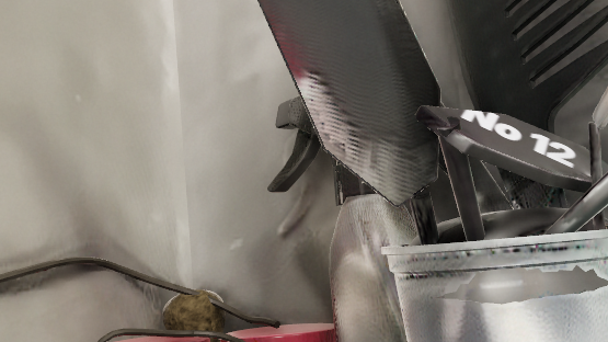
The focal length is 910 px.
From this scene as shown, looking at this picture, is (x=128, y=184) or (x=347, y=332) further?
(x=128, y=184)

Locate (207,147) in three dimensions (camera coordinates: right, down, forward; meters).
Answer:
(-0.052, -0.013, 0.495)

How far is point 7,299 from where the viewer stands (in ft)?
1.295

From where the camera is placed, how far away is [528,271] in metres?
0.299

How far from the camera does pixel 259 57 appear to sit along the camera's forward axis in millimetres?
478

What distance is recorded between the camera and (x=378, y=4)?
301 mm

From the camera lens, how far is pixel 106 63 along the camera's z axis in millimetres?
462

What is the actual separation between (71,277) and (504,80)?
0.217 m

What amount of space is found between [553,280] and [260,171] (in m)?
0.210

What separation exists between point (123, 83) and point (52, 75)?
0.047 meters

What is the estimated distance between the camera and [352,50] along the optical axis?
30.5 cm

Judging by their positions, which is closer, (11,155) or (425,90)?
(425,90)

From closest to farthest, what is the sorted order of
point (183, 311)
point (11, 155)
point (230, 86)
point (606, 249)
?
1. point (606, 249)
2. point (11, 155)
3. point (183, 311)
4. point (230, 86)

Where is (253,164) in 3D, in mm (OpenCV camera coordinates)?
(-26, -3, 478)

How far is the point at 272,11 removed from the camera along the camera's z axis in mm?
305

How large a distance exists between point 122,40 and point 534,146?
0.812ft

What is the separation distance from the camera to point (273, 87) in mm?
473
